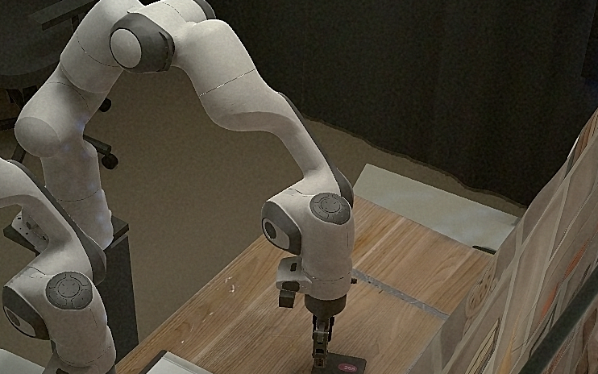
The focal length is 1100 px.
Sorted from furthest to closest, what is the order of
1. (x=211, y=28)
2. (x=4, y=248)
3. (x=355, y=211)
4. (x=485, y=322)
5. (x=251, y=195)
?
(x=251, y=195), (x=4, y=248), (x=355, y=211), (x=211, y=28), (x=485, y=322)

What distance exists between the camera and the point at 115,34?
1.855 metres

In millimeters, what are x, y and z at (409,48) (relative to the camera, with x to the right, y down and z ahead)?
(375, -470, 3749)

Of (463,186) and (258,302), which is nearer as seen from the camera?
(258,302)

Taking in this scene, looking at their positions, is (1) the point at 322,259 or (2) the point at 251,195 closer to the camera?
(1) the point at 322,259

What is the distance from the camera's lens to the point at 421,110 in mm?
3866

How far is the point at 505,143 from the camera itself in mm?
3726

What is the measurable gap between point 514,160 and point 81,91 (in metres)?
1.993

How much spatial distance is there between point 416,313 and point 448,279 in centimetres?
12.6

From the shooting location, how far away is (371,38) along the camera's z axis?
3.837 meters

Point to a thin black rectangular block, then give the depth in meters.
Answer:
(337, 367), 2.082 meters

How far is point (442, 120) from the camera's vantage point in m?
3.841

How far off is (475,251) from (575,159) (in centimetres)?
112.1

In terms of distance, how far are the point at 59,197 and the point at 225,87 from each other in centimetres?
55.4

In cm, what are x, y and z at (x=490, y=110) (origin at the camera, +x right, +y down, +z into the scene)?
(63.8, -25.4, 366.4)

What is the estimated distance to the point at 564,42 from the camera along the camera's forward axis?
3.389m

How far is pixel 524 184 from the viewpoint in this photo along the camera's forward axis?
12.348 ft

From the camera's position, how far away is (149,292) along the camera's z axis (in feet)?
11.393
